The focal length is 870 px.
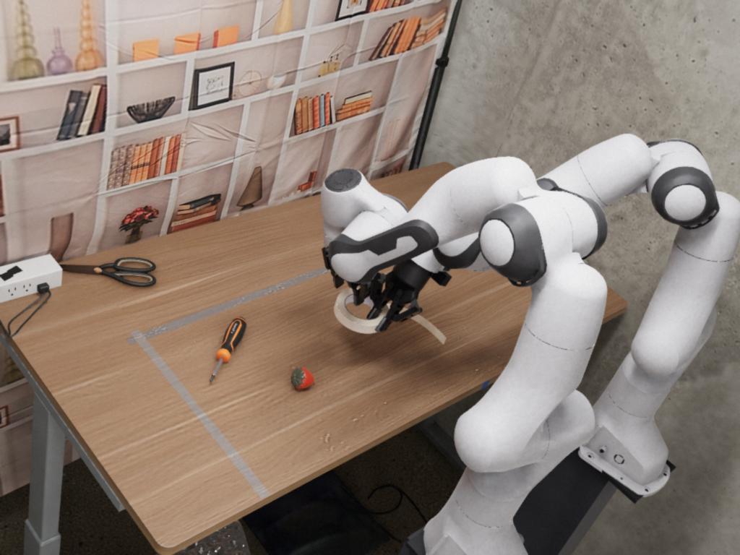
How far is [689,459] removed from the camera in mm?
2394

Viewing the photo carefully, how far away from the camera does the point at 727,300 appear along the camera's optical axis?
2.195 meters

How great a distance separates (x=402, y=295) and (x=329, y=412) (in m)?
0.283

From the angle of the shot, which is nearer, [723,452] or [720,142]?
[720,142]

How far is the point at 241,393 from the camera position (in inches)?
69.47

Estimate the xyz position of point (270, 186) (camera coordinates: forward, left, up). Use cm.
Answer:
(224.2, 25.5, 23.2)

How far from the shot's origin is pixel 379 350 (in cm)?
197.4

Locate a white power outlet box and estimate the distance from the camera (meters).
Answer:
(32, 271), 1.805 meters

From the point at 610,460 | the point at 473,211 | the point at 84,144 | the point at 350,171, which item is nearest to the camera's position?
the point at 473,211

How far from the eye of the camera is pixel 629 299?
7.879ft

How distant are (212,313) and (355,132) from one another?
2.357 feet

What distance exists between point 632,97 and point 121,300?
4.452ft

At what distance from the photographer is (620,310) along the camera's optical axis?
7.739ft

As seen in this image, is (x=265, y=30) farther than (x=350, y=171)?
Yes

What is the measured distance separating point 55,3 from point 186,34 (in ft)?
0.985

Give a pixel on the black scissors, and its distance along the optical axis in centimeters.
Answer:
(97, 269), 191.7 centimeters

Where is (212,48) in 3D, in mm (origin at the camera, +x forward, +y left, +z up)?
(1807, 325, 472)

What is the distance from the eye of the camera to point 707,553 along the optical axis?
2.432m

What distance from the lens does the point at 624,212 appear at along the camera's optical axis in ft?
7.687
